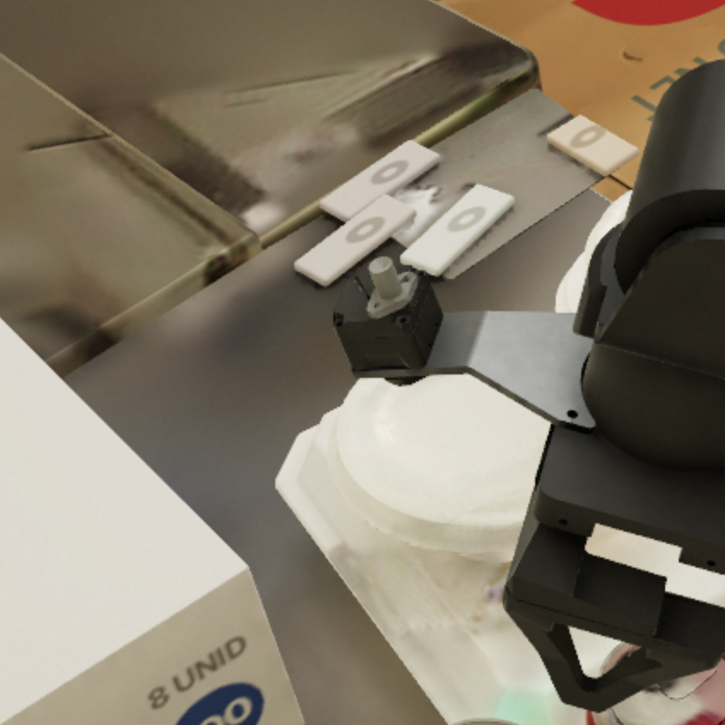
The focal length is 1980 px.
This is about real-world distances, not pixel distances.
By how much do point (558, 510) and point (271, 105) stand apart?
2.462ft

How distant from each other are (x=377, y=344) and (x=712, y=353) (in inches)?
4.49

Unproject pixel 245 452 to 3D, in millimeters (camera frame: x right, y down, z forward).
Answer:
(-59, 46, 1008)

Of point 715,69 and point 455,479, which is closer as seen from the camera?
point 715,69

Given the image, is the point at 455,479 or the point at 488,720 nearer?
the point at 488,720

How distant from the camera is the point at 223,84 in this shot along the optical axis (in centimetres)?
131.4

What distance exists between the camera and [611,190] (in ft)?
7.960

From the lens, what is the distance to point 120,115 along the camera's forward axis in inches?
51.57

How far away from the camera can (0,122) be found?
4.090 feet

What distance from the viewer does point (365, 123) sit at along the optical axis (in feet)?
4.104

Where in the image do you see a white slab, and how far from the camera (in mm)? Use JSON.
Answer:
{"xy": [347, 250], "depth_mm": 1101}

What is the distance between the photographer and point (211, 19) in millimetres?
1376

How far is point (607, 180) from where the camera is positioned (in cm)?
244.2

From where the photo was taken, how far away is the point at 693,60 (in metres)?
2.588

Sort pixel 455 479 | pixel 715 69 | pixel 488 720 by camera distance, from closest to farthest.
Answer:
pixel 715 69, pixel 488 720, pixel 455 479

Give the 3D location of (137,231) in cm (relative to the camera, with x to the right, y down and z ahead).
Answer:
(-12.7, -7.3, 114.0)

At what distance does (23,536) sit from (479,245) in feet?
1.237

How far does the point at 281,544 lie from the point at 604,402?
1.298 feet
